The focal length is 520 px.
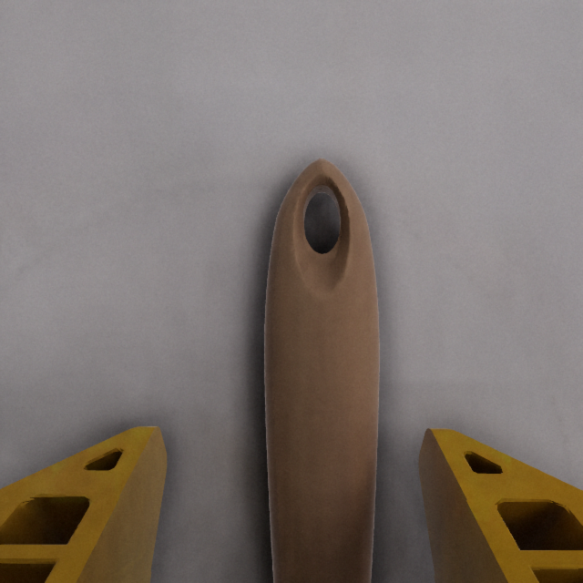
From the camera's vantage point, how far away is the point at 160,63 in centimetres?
11.7

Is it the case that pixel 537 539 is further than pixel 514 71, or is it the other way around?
pixel 514 71

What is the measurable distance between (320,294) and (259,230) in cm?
2.5

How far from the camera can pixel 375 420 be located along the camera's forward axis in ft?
0.35

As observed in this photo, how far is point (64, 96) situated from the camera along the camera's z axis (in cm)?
11.7

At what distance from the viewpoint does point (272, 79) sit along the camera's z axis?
11.7 cm

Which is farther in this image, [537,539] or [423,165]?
[423,165]

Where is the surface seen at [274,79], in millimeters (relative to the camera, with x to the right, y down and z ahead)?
(-4, -48, 117)

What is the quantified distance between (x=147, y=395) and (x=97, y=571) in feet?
0.15

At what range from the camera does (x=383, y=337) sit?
0.12 metres

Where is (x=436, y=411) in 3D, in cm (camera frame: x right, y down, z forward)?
(3.3, 2.7, 11.8)

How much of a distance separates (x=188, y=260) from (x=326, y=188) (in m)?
0.04

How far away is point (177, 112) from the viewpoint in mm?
117

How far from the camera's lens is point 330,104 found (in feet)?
0.39

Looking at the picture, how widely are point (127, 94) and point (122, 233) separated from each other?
0.03 m

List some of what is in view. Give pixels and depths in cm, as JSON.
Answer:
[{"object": "brown slotted spoon", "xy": [326, 536], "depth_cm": 10.1}]

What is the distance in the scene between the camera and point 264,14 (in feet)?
0.38
